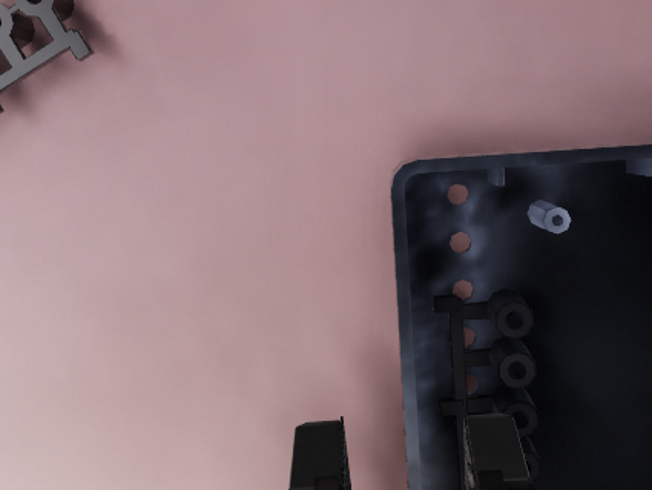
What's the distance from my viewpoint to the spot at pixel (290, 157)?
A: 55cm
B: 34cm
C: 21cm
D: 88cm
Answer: C
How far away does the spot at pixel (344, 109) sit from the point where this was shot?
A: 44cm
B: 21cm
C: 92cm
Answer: B
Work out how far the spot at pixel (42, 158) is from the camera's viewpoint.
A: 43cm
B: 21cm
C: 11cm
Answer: B
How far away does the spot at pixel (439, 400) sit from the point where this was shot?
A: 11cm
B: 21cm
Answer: B
